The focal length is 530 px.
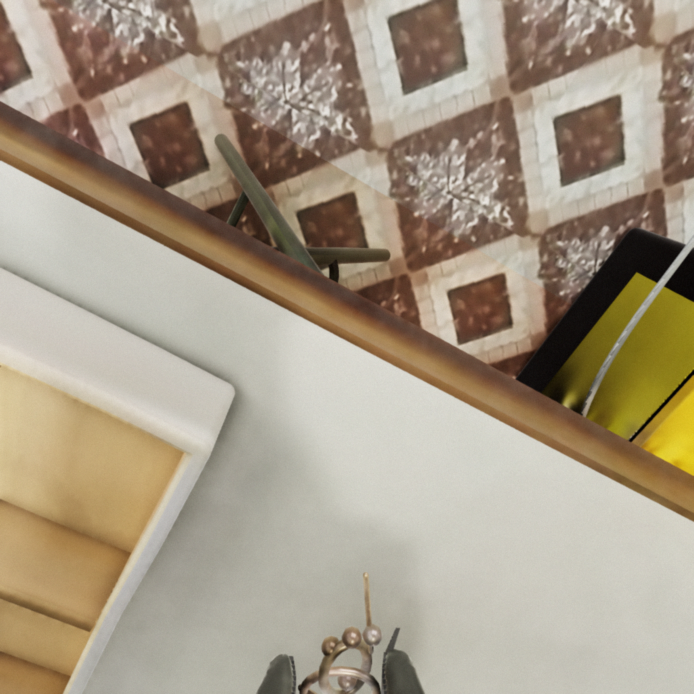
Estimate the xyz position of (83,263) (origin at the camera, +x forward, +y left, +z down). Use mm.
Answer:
(99, 49, -16)

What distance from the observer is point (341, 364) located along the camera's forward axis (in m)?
0.106

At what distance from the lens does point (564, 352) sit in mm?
815

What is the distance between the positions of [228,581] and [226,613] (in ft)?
0.036

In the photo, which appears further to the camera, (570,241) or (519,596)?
(570,241)

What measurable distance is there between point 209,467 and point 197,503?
10 millimetres

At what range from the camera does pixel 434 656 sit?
0.450 ft

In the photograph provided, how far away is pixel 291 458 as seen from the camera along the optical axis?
11.5 cm

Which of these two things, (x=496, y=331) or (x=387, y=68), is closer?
(x=387, y=68)

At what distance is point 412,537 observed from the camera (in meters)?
0.122

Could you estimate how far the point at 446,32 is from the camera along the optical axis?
2.393 ft

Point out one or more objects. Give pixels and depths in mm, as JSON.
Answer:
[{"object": "earring", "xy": [352, 640], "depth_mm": 86}]

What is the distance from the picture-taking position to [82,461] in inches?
4.39

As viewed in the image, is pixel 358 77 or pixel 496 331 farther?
pixel 496 331

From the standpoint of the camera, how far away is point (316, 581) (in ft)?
0.421

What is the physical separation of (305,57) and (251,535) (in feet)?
2.523

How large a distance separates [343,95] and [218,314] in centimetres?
75.0

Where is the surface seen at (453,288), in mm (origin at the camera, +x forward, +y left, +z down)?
(868, -174, -96)
